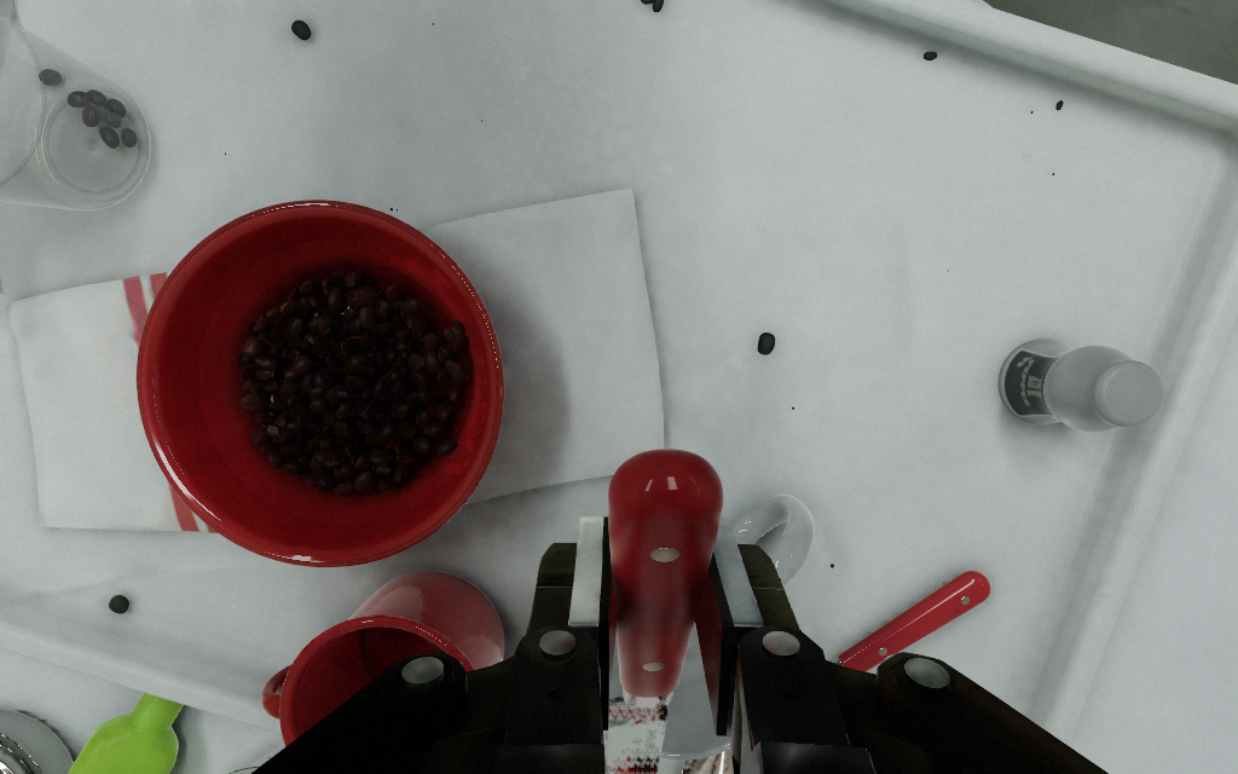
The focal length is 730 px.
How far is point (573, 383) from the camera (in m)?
0.376
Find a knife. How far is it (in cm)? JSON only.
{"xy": [686, 507], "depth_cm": 10.4}
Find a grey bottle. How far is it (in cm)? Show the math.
Pixel: (1047, 390)
Edges: (998, 375), (1162, 398)
Span in the image = √((1162 − 998)² + (398 − 375)²) = 166 px
Physical span ≈ 7.5 cm
Depth = focal length × physical span ÷ span in the image = 730 × 7.5 ÷ 166 = 33.0 cm
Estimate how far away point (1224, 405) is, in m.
0.379
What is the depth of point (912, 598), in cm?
38.6
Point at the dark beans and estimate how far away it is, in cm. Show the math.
Pixel: (359, 358)
Edges: (349, 337), (357, 418)
Span in the image = √((357 − 349)² + (418 − 337)²) = 81 px
Physical span ≈ 4.2 cm
Depth = focal length × physical span ÷ span in the image = 730 × 4.2 ÷ 81 = 37.9 cm
